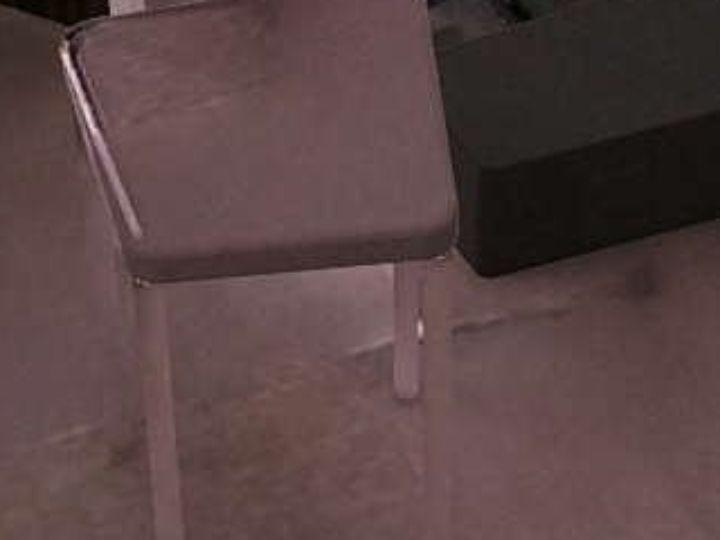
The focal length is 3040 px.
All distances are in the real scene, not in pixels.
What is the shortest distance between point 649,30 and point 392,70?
573 mm

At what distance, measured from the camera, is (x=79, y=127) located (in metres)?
2.257

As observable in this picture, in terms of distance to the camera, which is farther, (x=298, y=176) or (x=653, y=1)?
(x=653, y=1)

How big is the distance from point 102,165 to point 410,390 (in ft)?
1.692

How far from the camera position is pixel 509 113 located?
2607 mm

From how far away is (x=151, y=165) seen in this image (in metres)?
2.096

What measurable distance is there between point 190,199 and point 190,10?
0.207 m

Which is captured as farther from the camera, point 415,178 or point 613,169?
point 613,169

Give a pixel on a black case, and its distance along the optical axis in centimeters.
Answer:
(640,127), 259.1 centimeters

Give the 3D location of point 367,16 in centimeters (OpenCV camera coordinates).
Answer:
(0.6, -18.4, 221.1)

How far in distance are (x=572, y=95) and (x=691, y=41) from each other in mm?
129

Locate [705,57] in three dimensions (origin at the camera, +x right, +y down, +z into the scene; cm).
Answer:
(30.1, -18.5, 265.7)

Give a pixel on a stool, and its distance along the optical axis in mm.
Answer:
[205,154], 2104 mm

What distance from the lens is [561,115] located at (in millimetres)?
2604

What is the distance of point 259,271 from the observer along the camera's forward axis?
2.055 metres

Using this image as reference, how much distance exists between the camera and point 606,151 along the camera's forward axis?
2.590 metres

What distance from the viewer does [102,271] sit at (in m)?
2.356

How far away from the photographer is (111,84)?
2160 millimetres
